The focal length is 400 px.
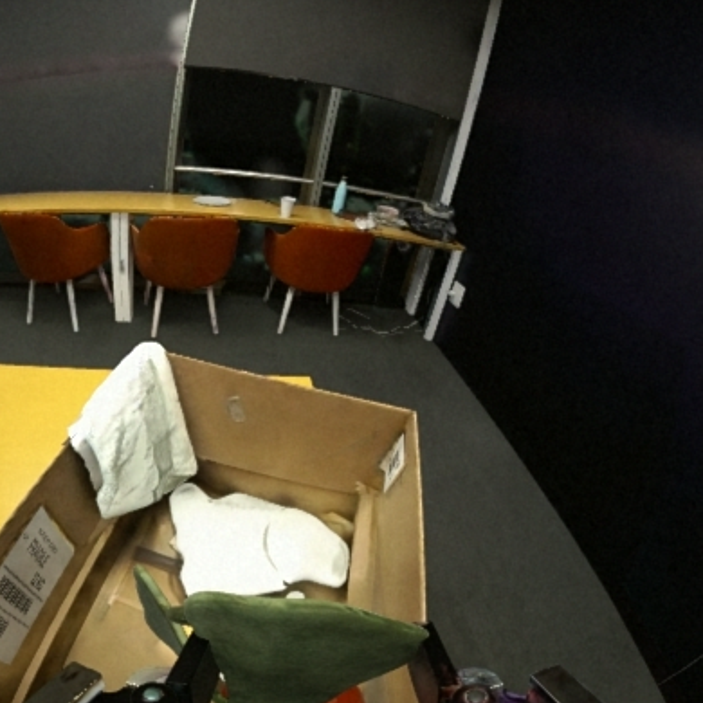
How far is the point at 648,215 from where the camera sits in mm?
1323

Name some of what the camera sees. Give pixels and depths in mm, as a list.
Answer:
- chair (172, 220): 1753 mm
- white cloth (130, 429): 387 mm

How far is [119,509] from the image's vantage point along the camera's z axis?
374mm

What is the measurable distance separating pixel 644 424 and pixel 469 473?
2.882 feet

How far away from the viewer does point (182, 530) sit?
48.6 centimetres

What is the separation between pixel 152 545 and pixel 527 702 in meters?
0.579

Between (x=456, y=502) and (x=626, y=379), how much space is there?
933mm

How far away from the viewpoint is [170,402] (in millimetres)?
472

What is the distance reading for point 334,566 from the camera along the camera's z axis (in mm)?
521

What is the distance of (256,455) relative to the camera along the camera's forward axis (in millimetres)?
549

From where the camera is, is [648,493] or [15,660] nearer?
[15,660]

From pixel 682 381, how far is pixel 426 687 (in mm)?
1677

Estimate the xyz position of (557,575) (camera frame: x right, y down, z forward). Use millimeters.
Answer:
(920, 965, 1408)

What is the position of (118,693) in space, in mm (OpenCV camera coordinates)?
(-59, 90, 65)

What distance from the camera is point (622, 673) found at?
3.234ft

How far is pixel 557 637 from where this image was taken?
3.762 feet

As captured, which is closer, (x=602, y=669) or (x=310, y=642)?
(x=310, y=642)

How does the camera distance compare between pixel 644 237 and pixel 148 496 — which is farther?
pixel 644 237
